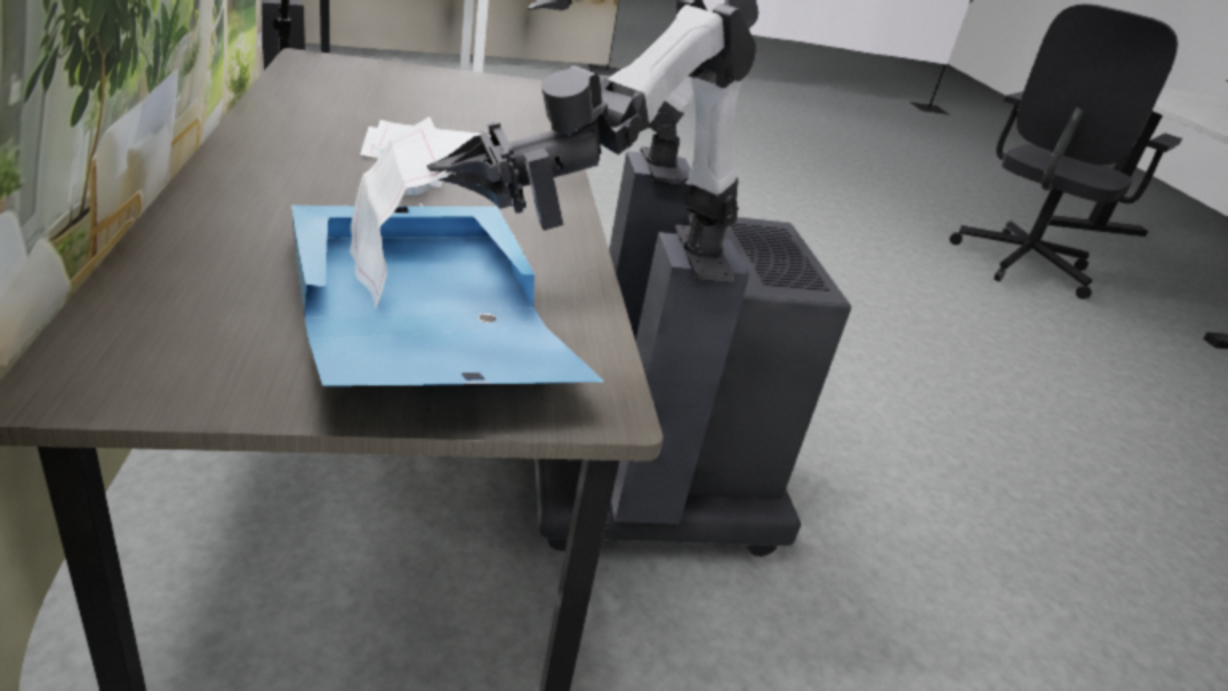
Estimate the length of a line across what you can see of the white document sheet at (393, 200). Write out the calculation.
Actual size: about 22.2 cm
Edge pixels: (355, 265), (436, 131)
Size in the image = sqrt((436 - 355)^2 + (265 - 131)^2) = 157 px
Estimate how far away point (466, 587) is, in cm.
167.9
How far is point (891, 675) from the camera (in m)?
1.668
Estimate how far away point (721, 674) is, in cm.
160.4
